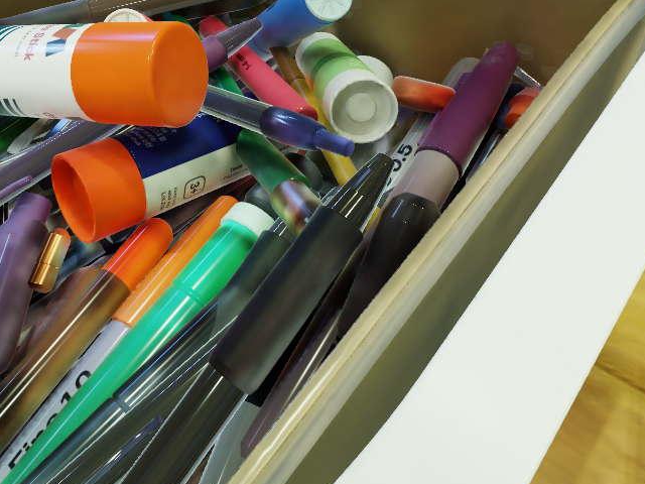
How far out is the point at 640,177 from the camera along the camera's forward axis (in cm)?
10.1

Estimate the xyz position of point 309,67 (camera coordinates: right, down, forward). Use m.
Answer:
(-0.005, -0.059, 0.207)

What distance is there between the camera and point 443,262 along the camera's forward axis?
0.112 m

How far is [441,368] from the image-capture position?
0.279ft

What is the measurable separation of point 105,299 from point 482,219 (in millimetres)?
101

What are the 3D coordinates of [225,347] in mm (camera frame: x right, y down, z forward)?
(-19, 20, 124)

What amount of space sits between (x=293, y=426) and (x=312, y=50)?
0.155m

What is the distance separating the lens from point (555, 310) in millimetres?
89

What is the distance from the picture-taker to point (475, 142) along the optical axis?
0.168 m

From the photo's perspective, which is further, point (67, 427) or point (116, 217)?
point (116, 217)

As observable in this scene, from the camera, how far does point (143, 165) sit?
0.172 meters

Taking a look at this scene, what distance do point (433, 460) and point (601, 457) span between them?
0.510 meters

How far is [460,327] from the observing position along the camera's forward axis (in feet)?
0.290

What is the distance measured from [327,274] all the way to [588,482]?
467 millimetres

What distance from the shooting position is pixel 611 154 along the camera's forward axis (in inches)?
4.10

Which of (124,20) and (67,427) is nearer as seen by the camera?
(67,427)
